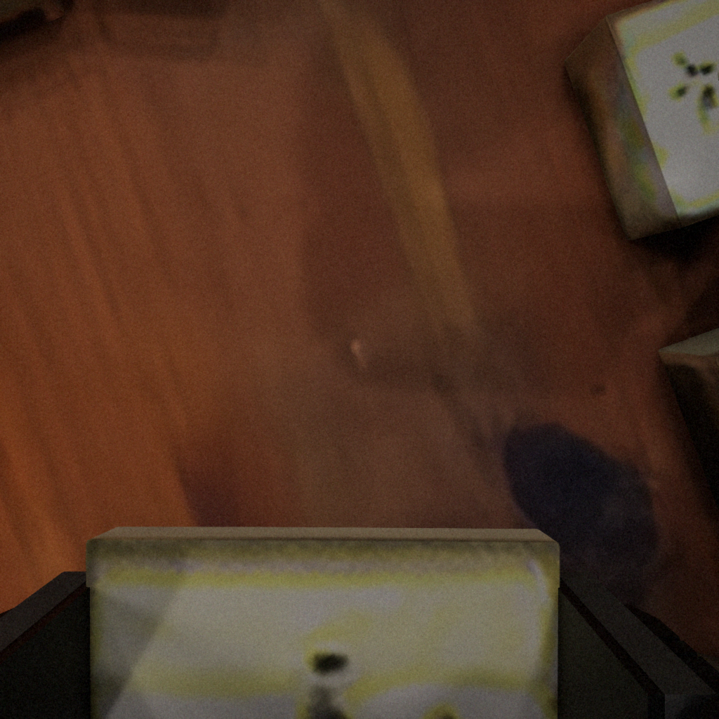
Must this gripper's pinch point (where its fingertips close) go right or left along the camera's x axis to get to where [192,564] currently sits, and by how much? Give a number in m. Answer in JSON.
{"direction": "left", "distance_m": 0.018}

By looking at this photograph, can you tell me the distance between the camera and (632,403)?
16.1 centimetres

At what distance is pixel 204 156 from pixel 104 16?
43 mm

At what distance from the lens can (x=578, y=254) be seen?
0.159 metres

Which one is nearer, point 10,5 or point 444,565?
point 444,565

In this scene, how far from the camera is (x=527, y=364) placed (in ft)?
0.526

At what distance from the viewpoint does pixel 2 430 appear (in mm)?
159

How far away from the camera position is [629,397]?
0.528 feet

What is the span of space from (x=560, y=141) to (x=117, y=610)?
0.144 meters

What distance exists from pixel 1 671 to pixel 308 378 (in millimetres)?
102

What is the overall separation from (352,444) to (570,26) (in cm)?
12.0

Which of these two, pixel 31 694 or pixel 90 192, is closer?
pixel 31 694

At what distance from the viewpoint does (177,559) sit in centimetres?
8.6

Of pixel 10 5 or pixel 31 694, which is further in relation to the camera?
pixel 10 5

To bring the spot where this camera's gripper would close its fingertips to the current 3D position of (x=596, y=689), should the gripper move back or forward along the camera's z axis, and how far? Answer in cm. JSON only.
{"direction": "back", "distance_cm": 2.3}

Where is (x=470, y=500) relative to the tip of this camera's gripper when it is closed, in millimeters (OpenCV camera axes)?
(34, -6, 66)

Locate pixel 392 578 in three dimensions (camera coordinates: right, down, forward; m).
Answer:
(0.004, 0.030, 0.086)

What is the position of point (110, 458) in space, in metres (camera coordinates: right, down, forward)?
(-0.064, 0.025, 0.160)

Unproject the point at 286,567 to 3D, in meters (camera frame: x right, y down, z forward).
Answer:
(-0.010, 0.029, 0.086)

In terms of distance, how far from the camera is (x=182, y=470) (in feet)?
0.526

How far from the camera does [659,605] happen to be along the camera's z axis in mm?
163

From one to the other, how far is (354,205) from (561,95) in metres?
0.060

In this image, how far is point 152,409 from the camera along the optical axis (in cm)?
16.0

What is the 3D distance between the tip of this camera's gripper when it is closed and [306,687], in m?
0.010
